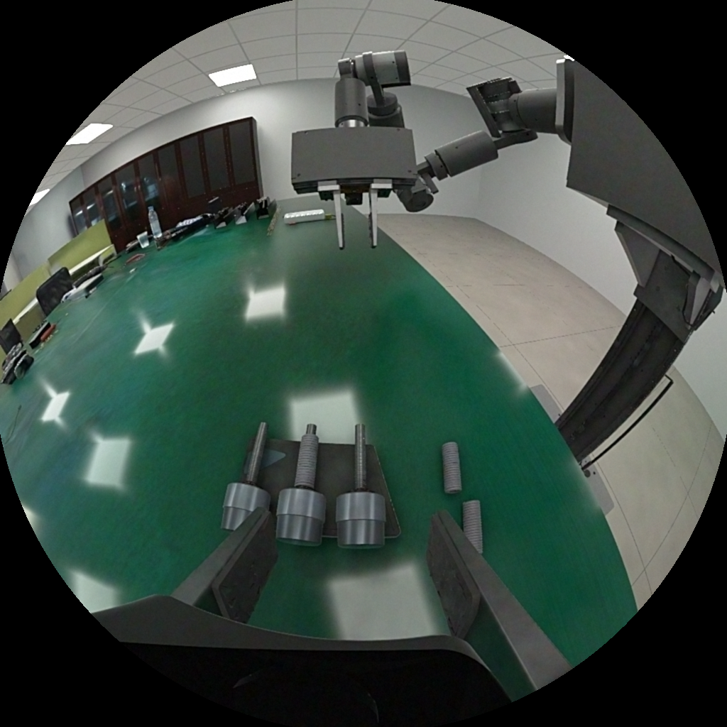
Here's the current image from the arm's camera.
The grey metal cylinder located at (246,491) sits 14.0cm from the camera.
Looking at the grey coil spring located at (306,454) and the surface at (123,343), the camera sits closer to the grey coil spring located at (306,454).
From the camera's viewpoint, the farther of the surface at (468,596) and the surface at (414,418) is the surface at (414,418).
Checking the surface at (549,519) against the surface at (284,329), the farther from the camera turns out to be the surface at (284,329).
